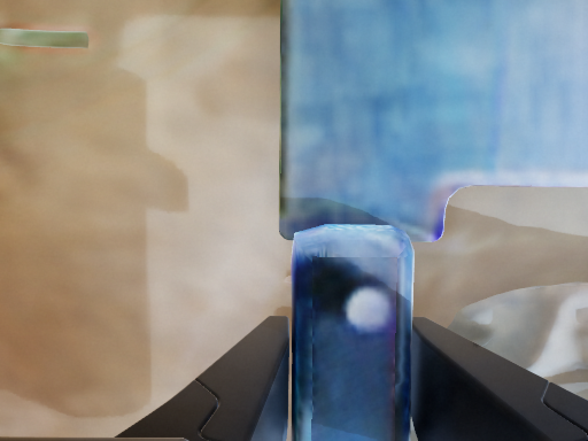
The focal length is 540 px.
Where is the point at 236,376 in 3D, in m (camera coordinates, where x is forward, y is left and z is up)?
(0.074, 0.008, -0.021)

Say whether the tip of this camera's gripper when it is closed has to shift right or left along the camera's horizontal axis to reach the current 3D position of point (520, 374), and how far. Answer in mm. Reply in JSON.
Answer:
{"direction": "right", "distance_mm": 24}

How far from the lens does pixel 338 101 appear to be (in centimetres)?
8.8

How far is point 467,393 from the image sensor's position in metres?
0.076

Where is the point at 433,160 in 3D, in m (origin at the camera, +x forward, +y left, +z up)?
(0.090, -0.023, 0.010)

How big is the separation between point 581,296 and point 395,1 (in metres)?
0.072

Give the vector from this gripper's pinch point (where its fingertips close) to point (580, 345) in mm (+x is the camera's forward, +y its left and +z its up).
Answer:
(6, -53, -2)

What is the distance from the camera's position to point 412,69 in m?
0.087

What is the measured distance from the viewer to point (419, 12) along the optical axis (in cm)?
8.5

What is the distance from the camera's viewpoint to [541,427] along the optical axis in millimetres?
61

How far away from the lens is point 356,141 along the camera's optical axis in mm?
89

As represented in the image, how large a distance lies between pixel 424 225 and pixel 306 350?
0.029 meters

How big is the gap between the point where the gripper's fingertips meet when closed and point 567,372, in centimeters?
5.7

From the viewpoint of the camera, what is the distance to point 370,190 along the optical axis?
0.091 m

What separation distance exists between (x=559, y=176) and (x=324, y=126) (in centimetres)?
4.1

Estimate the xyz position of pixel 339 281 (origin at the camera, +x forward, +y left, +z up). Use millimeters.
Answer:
(87, -7, -10)

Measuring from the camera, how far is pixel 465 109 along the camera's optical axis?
3.47 inches

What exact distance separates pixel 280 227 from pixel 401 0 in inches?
1.62

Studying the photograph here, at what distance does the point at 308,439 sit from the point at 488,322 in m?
0.048

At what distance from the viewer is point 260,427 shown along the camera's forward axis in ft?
0.211
